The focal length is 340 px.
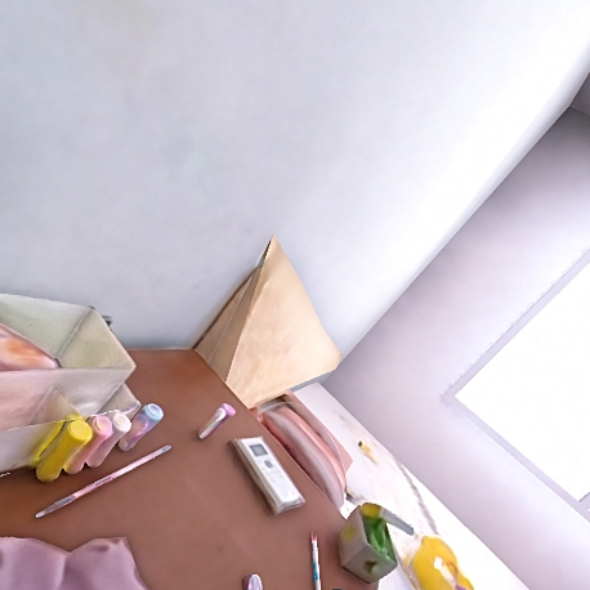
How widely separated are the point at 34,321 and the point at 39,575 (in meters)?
0.262

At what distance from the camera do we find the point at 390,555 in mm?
484

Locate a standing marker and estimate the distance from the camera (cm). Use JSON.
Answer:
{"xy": [147, 412], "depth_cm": 37.2}

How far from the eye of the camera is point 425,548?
3.616ft

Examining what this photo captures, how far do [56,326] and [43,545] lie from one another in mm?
249

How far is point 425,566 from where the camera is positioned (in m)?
1.032

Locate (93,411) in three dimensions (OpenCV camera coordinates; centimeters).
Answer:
(-24.5, 14.7, 38.9)

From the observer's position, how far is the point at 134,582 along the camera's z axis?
264 mm

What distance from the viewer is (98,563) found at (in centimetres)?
26.0

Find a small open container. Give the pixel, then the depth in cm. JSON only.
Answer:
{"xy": [360, 541], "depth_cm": 46.6}

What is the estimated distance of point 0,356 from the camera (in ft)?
0.996

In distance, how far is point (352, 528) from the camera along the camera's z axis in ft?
1.620

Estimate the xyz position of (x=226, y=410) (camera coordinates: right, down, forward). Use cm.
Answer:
(-10.4, 17.8, 48.3)

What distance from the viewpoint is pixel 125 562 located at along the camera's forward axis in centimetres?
27.4

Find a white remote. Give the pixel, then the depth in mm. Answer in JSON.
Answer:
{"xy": [285, 495], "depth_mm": 490}
